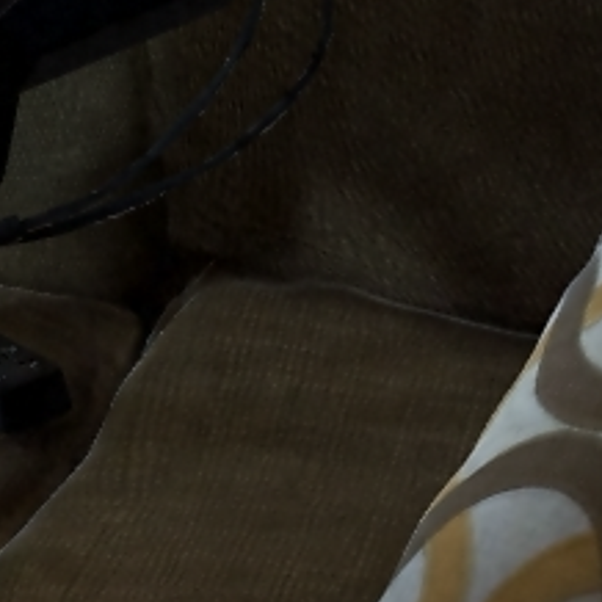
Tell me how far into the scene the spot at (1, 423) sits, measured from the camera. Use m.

1.76

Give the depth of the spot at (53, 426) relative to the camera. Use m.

1.79

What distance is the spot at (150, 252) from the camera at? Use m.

1.90

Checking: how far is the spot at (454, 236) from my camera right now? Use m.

1.83

